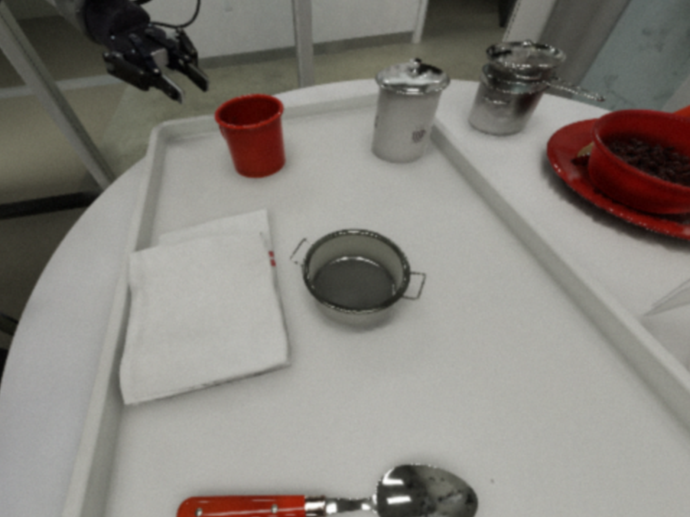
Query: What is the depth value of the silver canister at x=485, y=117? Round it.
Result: about 52 cm
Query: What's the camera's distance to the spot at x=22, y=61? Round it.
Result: about 100 cm
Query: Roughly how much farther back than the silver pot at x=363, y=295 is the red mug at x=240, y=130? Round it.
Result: about 7 cm
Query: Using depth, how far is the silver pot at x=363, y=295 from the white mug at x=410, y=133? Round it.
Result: about 25 cm
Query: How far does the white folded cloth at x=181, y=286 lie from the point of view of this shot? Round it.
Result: about 29 cm
